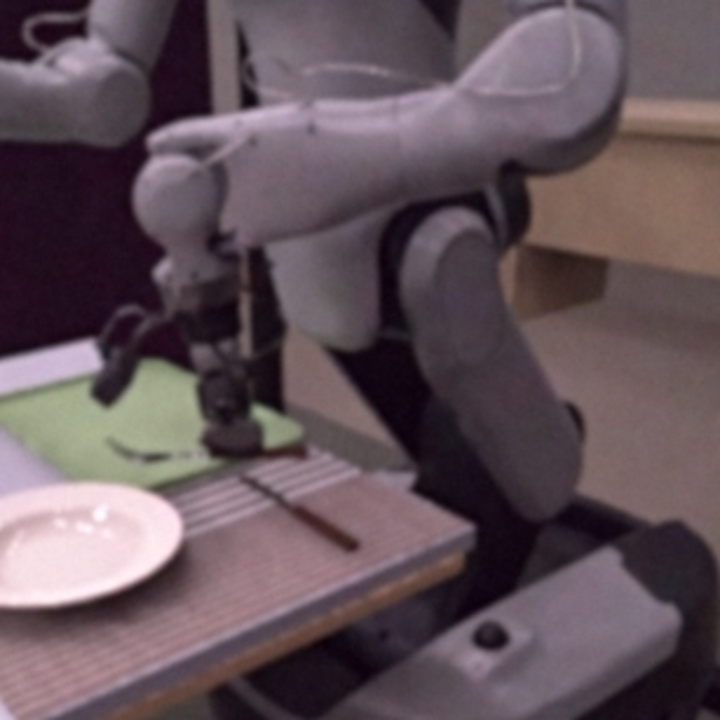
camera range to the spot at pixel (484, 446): 120.3 centimetres
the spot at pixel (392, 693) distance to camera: 110.9 centimetres
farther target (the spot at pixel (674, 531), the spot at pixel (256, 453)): the spot at pixel (674, 531)
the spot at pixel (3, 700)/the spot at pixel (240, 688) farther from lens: the spot at pixel (240, 688)
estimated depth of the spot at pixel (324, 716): 112.1 centimetres
